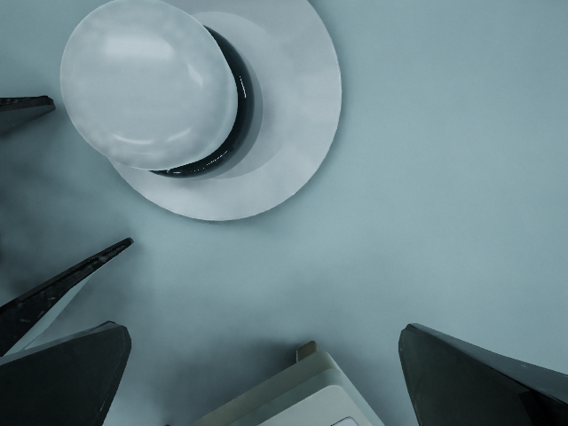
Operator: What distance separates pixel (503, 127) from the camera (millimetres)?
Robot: That's 207 mm.
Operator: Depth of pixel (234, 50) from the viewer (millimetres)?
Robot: Estimated at 156 mm.
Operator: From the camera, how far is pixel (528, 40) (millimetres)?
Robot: Close to 200 mm.
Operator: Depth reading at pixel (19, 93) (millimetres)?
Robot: Looks like 204 mm.
